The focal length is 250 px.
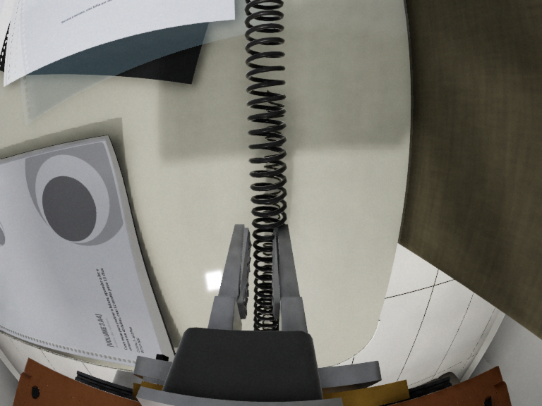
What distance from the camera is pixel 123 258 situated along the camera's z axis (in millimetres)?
168

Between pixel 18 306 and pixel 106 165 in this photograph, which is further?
pixel 18 306

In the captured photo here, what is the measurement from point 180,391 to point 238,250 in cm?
7.7

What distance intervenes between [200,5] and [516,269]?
0.251 meters

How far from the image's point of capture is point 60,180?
145 mm

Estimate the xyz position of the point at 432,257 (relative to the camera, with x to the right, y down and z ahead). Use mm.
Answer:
(123, 42, 164)

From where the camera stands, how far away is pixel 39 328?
0.585ft

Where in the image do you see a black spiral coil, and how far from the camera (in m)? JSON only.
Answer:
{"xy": [258, 249], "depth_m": 0.115}

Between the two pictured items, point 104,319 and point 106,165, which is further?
point 104,319

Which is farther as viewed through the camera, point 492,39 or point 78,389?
point 492,39

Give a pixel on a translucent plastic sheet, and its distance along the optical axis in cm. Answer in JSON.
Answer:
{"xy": [116, 58], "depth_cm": 13.1}

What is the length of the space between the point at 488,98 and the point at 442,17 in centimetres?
7.0

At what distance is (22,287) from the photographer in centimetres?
16.9

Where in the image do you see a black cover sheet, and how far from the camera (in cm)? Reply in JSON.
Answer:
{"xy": [185, 71], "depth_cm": 14.1}

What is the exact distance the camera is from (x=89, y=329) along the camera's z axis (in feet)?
0.603

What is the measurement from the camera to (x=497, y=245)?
108 mm

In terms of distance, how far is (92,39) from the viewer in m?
0.122

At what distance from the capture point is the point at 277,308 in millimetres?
86

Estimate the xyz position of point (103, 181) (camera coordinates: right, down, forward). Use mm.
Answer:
(-117, -15, 151)

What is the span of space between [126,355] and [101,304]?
0.059m
